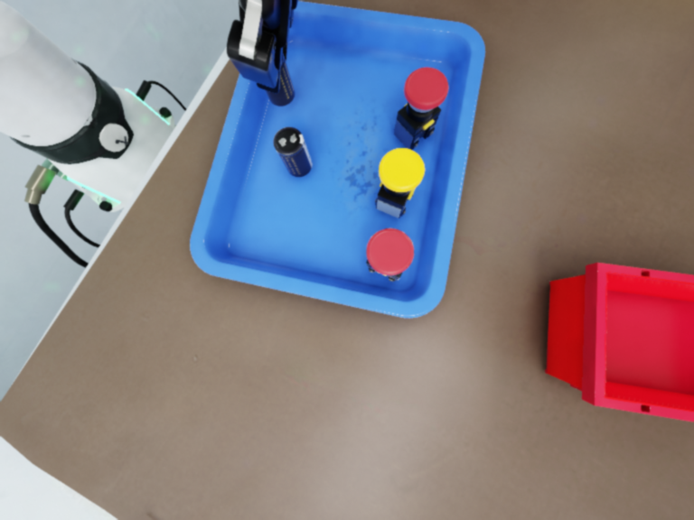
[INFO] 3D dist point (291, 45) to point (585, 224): 16.0 inches
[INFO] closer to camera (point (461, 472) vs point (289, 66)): Point (461, 472)
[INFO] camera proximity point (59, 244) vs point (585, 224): Point (585, 224)
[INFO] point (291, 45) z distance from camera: 14.2 inches
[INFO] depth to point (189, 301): 12.8 inches
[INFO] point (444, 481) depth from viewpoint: 11.2 inches
